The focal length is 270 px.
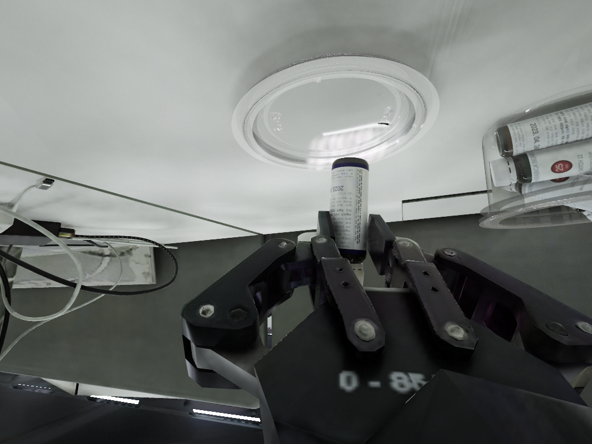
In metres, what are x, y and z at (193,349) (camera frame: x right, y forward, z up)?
(-0.032, 0.086, -0.039)

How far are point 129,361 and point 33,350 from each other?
18.27 inches

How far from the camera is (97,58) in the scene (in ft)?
0.42

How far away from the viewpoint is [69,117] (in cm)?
17.7

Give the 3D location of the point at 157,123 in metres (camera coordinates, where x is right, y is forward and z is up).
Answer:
(-0.098, 0.186, 0.071)

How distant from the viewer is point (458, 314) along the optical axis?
8.1cm

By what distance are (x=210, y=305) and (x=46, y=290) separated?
1300 mm

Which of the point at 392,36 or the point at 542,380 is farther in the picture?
the point at 392,36

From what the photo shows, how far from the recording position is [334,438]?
58mm

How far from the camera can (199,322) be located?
0.08m

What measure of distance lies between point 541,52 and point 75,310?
4.086ft

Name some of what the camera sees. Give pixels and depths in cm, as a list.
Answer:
- round lid (338, 124): 18.8 cm

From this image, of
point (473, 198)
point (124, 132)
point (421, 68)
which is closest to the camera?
point (421, 68)

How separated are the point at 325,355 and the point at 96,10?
15.6cm

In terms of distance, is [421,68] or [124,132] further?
[124,132]

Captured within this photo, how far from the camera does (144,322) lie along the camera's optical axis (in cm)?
81.5

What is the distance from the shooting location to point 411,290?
96 mm

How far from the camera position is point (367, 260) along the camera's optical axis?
60.6 centimetres
